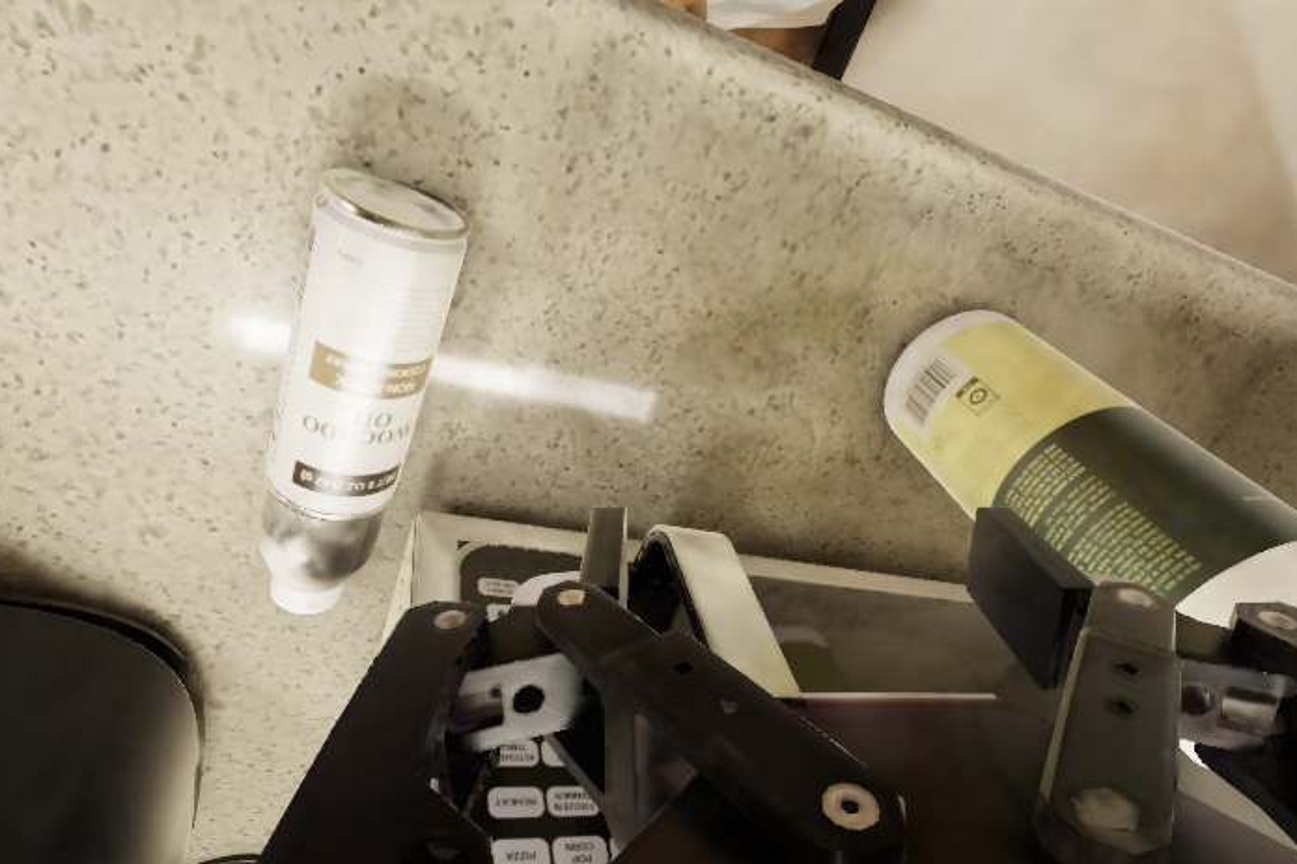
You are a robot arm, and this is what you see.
Check the length of the white cylindrical container at pixel column 366, row 338. [cm] No need to be exact.

About 20 centimetres.

Tell me the distance from the viewpoint to the white cylindrical container at pixel column 366, row 338. [cm] No need to be exact.

About 26 centimetres.

